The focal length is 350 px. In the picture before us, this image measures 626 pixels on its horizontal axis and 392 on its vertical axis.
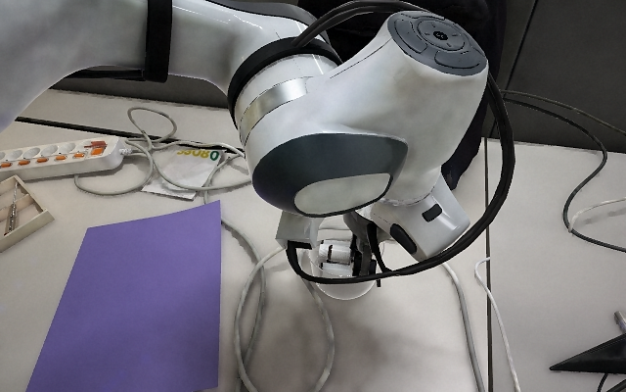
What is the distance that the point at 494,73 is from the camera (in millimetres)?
583

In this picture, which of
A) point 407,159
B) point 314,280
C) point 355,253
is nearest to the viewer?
point 407,159

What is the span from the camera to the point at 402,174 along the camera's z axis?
0.909 feet

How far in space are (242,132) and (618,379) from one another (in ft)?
1.737

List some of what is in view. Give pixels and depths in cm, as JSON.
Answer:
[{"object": "purple mat", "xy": [95, 338], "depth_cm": 51.7}, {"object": "power strip cord", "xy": [142, 183], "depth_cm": 72.9}, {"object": "small bottle", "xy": [341, 253], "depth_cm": 51.4}, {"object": "white power strip", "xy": [10, 164], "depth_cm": 77.0}, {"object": "white cables", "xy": [247, 283], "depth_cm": 54.2}, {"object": "screwdriver", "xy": [13, 220], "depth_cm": 67.5}]

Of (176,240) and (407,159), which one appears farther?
(176,240)

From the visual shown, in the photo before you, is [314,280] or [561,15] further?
[561,15]

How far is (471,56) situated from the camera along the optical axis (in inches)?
8.53

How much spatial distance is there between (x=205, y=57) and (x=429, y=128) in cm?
17.5

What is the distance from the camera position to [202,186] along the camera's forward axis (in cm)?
72.8

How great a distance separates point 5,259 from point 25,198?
0.451 ft

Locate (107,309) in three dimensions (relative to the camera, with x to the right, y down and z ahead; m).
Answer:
(-0.320, 0.175, 0.548)

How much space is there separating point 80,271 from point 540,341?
0.711 metres

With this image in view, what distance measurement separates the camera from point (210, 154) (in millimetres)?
778

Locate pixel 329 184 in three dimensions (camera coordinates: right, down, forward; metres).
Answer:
(0.011, -0.007, 0.232)

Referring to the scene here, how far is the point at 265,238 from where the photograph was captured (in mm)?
622

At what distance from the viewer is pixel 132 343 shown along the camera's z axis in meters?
0.507

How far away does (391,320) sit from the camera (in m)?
0.502
